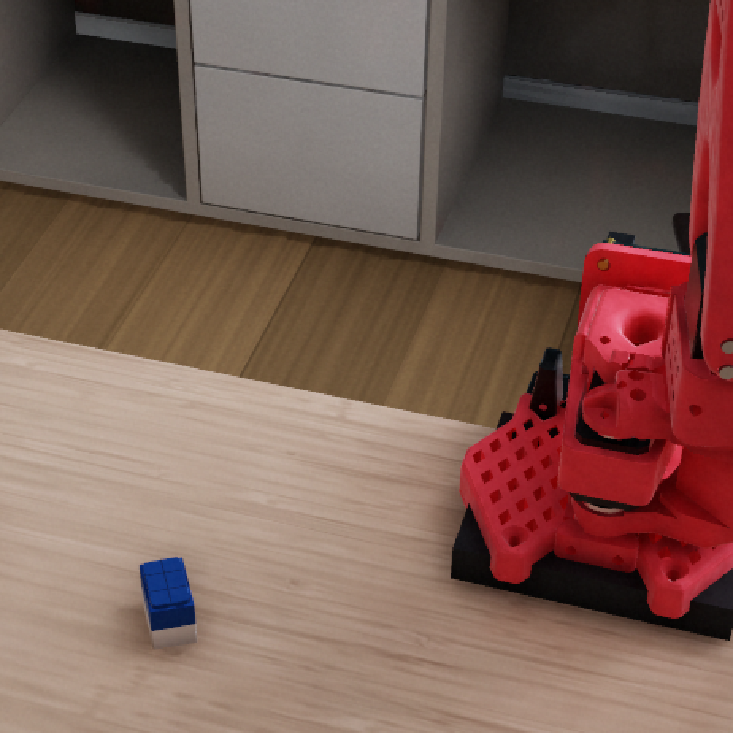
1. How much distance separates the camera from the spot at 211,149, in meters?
2.00
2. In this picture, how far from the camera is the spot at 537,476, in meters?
0.63
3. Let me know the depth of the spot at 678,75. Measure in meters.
2.16
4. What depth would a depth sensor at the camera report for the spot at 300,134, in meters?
1.95
